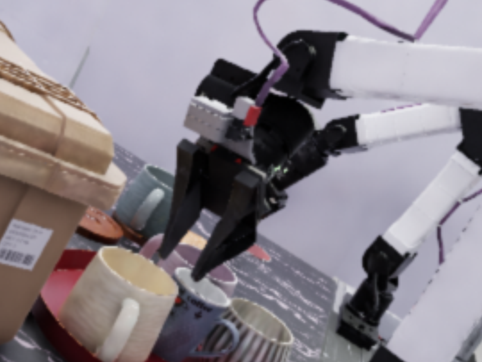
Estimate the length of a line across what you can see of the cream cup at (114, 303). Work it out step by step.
Real span ~ 9.7 cm
Opposite edges: (78, 279), (160, 333)
Span in the image = sqrt((160 - 78)**2 + (333 - 279)**2) = 98 px
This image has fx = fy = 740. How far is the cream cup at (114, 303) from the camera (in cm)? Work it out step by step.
Distance from the camera = focal length * real span / span in the image = 740 * 9.7 / 98 = 73.2 cm
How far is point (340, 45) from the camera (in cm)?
73.0
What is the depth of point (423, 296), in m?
0.691
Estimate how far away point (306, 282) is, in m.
1.430
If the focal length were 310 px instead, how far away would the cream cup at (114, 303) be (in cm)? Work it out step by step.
Distance from the camera = focal length * real span / span in the image = 310 * 9.7 / 98 = 30.7 cm
